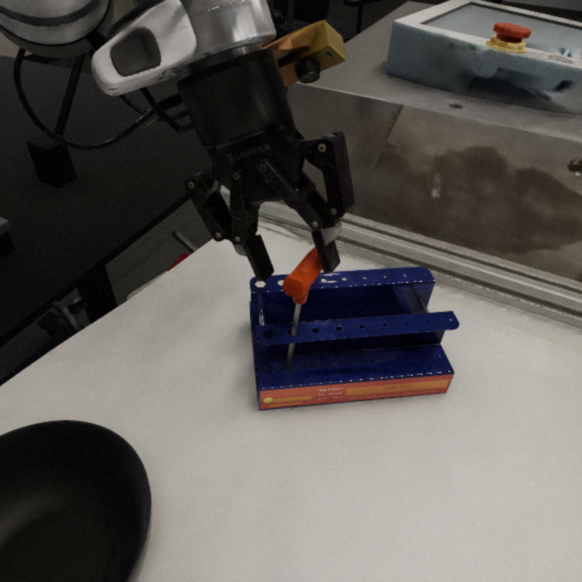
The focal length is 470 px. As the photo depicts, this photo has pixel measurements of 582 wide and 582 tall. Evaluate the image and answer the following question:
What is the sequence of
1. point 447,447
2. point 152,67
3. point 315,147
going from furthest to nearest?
1. point 447,447
2. point 315,147
3. point 152,67

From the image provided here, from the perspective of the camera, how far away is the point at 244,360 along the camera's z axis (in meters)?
0.51

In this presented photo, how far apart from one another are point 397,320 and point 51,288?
437 millimetres

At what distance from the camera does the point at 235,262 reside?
2.057 feet

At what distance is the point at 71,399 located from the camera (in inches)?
17.98

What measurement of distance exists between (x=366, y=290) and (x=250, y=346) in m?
0.14

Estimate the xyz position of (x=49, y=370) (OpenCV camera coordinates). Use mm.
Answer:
(-240, 79, 472)

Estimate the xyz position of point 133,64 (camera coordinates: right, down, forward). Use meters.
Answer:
(-0.100, -0.144, 0.300)

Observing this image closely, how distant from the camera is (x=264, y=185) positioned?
14.50 inches

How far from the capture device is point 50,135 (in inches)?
16.38

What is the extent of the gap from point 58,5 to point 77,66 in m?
0.53

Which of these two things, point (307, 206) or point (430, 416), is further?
point (430, 416)

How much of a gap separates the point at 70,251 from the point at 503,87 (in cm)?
58.6

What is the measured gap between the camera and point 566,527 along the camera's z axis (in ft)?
1.26

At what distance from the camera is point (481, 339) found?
0.54 m

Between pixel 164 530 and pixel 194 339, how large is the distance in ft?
0.66

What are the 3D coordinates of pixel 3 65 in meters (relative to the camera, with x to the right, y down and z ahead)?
(-0.758, -0.593, 1.249)

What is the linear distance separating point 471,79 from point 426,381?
34.5 centimetres

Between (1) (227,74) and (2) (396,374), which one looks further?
(2) (396,374)

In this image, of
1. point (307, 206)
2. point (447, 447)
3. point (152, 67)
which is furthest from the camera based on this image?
point (447, 447)

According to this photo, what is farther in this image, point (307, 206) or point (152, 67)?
point (307, 206)

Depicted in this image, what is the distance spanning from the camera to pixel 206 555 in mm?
363

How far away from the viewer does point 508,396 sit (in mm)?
479
